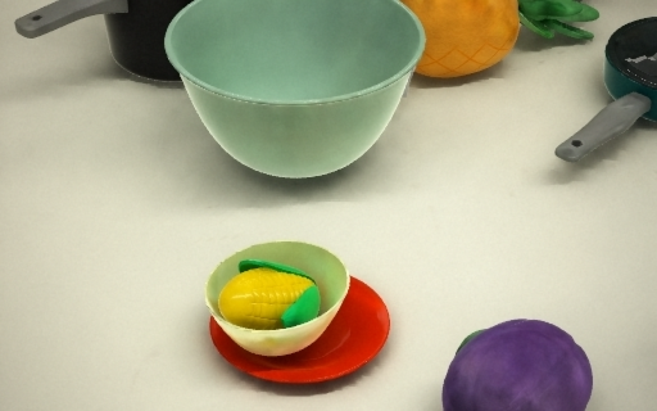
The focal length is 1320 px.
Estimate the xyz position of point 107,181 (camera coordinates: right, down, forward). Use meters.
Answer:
(-0.146, -0.016, 0.873)

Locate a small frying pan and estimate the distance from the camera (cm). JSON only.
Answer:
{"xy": [637, 100], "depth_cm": 90.6}

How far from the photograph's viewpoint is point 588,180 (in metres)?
0.874

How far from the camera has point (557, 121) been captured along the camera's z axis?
93.2 cm

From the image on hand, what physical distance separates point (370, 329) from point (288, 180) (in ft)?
0.541

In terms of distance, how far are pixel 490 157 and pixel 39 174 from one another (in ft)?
0.996

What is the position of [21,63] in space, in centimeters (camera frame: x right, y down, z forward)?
(-23.2, -10.7, 99.7)

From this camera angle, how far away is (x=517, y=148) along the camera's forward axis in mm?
905

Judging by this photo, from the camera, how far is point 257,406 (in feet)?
2.314

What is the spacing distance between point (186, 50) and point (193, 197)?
9.8cm

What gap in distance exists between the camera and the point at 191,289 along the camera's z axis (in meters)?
0.784

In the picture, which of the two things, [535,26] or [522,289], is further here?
[535,26]

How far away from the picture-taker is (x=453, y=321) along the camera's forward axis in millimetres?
760

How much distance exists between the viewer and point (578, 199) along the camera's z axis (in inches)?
33.72

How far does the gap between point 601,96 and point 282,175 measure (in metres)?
0.257

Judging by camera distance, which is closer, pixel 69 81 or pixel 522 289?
pixel 522 289

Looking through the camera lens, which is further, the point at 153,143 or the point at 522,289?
the point at 153,143

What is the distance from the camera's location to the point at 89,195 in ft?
2.821
